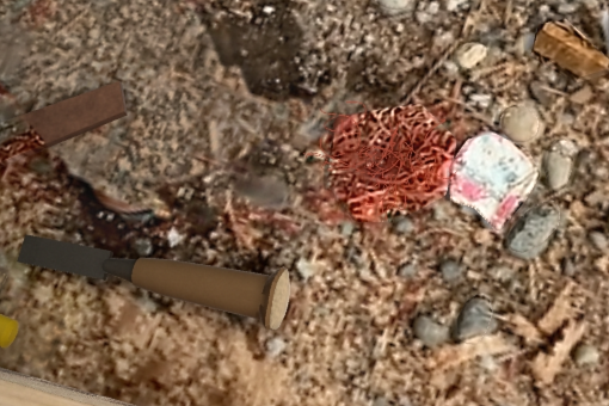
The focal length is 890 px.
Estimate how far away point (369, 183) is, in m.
0.74
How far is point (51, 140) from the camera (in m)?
0.76
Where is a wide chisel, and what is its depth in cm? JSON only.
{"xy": [168, 278], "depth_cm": 70.7}
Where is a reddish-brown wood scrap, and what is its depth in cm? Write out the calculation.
Pixel: (81, 120)
Edges: (43, 107), (56, 144)
Span in the image = √((56 - 43)² + (144 - 107)²) = 39 px
True span ≈ 3.5 cm
Depth = focal length × true span / span in the image = 890 × 3.5 / 39 = 79.9 cm
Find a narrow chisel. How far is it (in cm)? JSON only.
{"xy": [5, 327], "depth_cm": 66.4}
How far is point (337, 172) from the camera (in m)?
0.75
